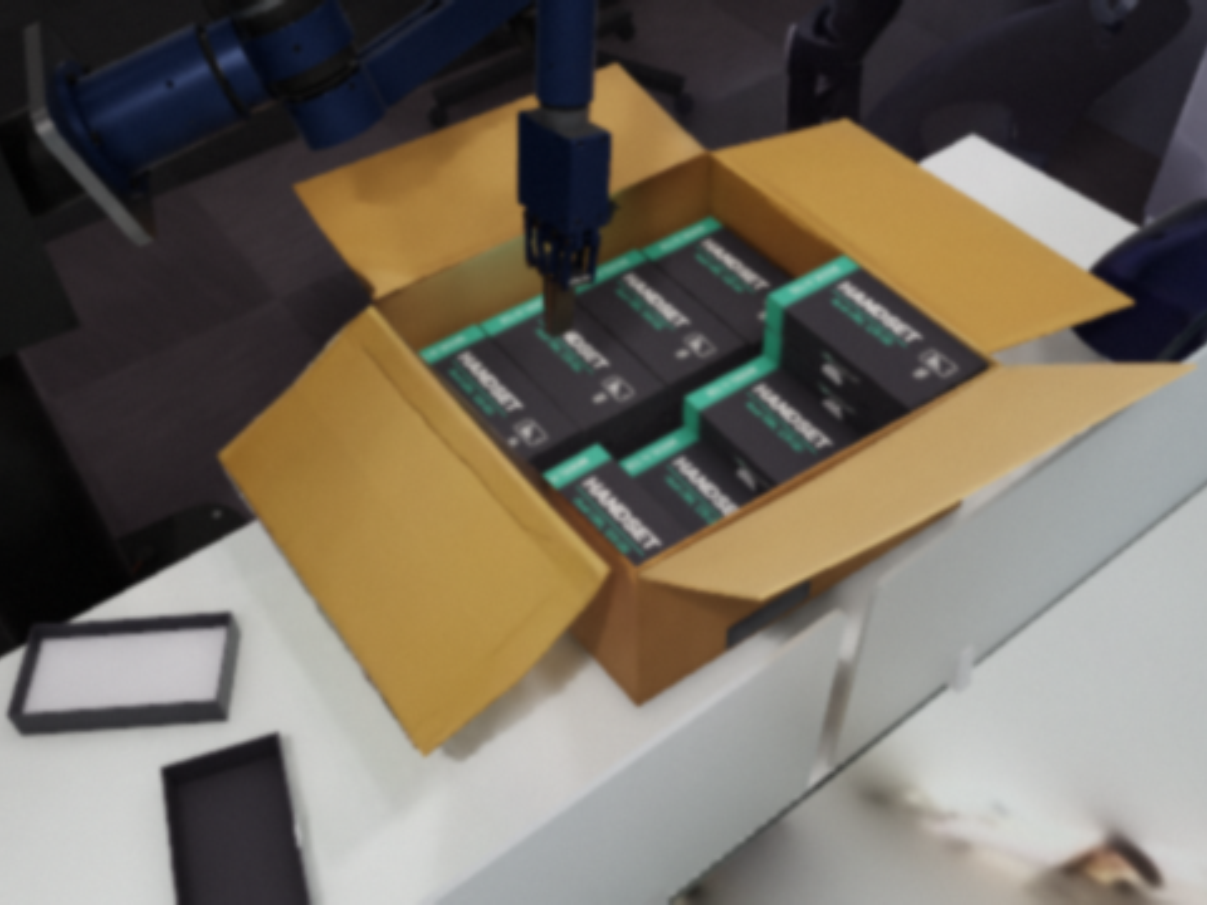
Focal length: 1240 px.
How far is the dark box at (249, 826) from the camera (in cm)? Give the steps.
Physical size: about 11.6 cm
Opposite edges: (168, 842), (298, 817)
Size in pixels = sqrt((298 - 168)^2 + (842 - 817)^2) = 132 px
Distance = focal length * physical size / size in pixels = 1240 * 11.6 / 132 = 109.0 cm
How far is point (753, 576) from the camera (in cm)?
86.5
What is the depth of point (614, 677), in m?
1.173
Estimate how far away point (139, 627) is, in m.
1.216
